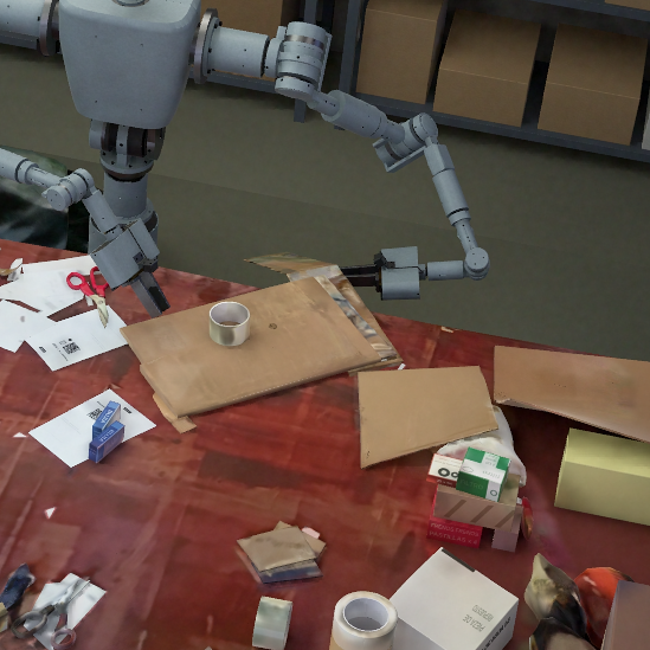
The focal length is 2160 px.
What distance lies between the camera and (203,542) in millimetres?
4083

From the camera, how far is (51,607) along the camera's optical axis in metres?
3.900

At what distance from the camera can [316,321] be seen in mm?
4593

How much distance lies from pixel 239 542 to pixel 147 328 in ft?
2.104

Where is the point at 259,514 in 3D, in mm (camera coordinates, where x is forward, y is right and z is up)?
(4157, -125, -364)

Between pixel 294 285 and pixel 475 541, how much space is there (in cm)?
83.1

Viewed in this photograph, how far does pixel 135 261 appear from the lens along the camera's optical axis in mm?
4435

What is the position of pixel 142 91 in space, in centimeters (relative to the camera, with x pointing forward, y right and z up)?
(471.9, -39.8, 51.0)

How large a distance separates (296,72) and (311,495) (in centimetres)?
97.8

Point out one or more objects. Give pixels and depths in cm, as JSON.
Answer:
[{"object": "flat brown cardboard", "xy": [327, 325], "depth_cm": 458.8}, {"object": "long cut paper", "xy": [84, 268], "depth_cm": 469.6}, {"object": "brown cardboard sheet", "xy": [424, 420], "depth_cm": 436.3}, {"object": "small box", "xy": [506, 539], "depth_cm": 412.5}, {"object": "white cardboard box", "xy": [444, 612], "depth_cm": 386.0}]

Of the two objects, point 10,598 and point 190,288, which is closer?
point 10,598

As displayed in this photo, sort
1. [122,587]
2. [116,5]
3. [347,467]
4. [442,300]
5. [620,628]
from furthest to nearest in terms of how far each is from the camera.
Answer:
[442,300] > [116,5] > [347,467] > [122,587] > [620,628]

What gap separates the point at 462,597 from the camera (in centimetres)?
389.4

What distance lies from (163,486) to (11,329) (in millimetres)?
557

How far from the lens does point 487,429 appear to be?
4304mm

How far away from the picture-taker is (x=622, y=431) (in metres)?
4.202

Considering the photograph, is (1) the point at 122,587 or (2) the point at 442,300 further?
(2) the point at 442,300

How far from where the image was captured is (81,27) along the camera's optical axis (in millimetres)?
4632
